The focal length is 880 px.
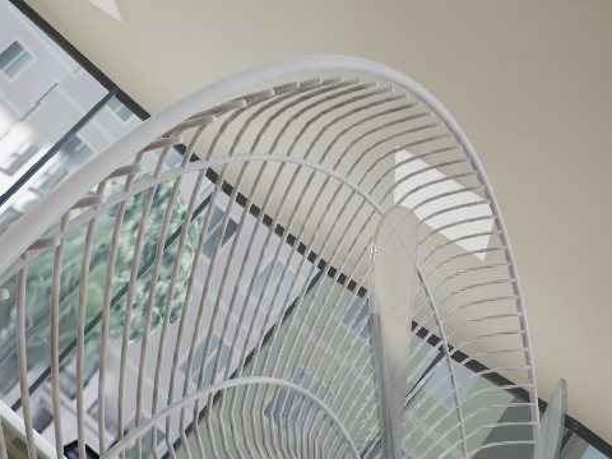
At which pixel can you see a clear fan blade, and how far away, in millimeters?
[388, 314], 180 millimeters

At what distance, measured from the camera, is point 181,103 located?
139 millimetres

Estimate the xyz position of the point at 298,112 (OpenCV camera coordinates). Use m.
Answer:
(-0.002, -0.029, 0.223)

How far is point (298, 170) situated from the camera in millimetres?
246

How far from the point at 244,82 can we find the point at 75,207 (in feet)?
0.14

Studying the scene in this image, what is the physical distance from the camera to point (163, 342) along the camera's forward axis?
21.7 centimetres

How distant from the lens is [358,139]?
261mm

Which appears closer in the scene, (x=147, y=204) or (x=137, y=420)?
(x=147, y=204)

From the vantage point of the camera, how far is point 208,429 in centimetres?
24.7

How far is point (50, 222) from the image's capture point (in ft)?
0.37

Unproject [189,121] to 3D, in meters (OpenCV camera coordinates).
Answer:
(-0.020, -0.018, 0.150)

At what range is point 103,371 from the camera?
0.20 meters

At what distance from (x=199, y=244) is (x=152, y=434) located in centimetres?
5.0

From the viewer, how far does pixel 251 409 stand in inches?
10.65

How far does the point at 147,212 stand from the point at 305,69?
0.147ft

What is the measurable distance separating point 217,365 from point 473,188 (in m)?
0.12

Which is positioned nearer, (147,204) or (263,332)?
(147,204)

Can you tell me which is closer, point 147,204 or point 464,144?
point 147,204
